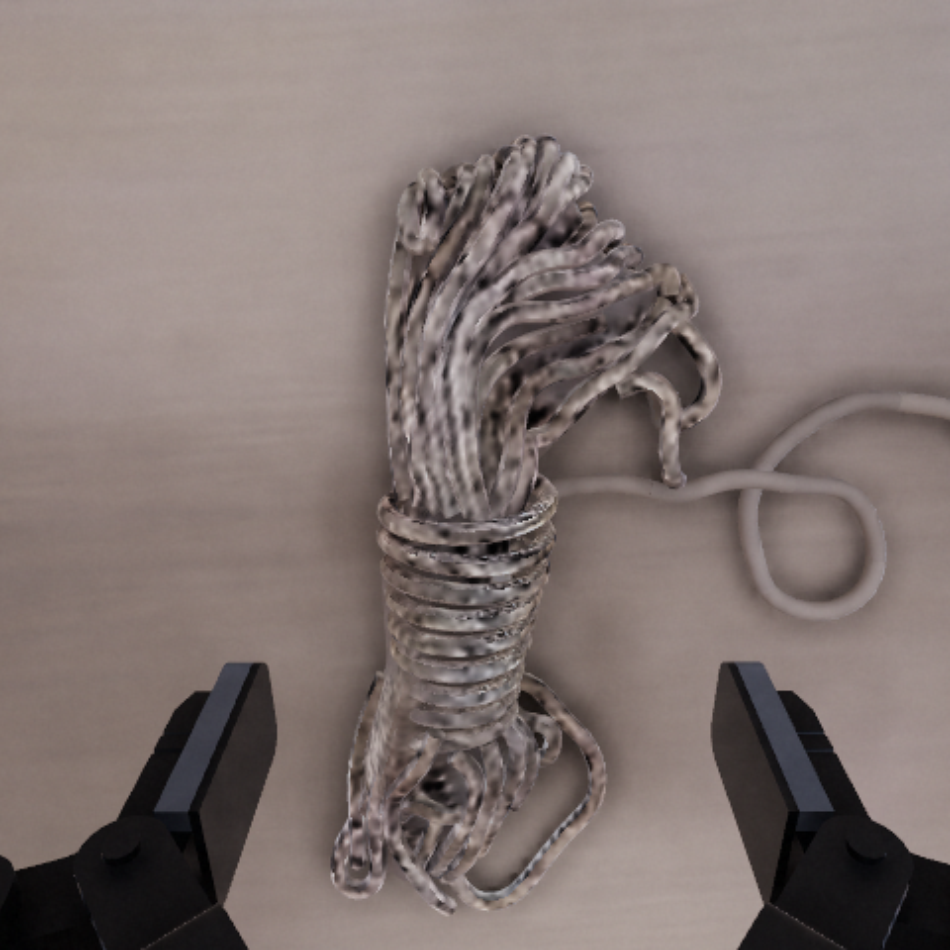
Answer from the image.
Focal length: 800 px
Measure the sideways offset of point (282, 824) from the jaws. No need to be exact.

0.06 m to the left

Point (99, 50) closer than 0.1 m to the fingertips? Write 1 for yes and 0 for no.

0

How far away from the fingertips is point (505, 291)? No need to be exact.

0.08 m

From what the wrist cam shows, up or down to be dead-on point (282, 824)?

down

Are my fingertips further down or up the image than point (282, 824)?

up

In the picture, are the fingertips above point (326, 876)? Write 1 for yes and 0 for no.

1

